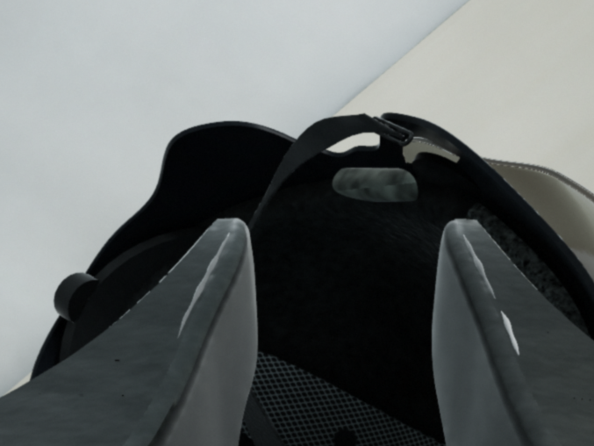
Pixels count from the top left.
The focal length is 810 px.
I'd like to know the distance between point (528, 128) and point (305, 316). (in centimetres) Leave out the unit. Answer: 19.1
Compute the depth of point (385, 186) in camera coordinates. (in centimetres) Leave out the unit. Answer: 27.4
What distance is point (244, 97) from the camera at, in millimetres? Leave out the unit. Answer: 684
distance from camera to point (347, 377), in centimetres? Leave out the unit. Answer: 40.3
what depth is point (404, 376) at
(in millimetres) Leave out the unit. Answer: 388
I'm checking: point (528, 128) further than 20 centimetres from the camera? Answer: Yep.
